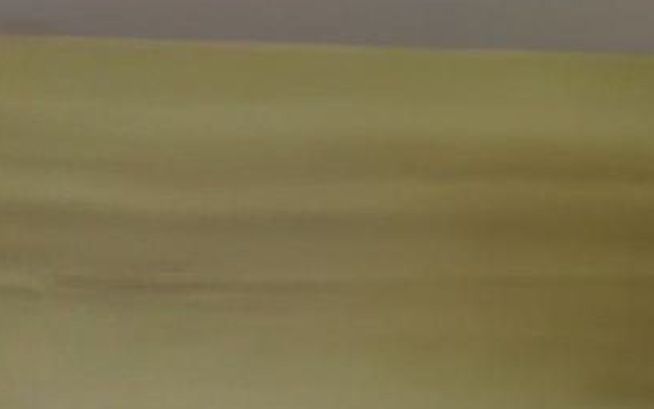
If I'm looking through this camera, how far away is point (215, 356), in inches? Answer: 14.9 inches
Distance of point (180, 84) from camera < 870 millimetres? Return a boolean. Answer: True
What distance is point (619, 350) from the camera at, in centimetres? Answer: 37.5 centimetres
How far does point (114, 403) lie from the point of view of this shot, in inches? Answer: 14.9 inches
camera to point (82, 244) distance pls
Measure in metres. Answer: 0.387 metres
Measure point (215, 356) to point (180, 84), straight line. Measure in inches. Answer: 3.8 inches
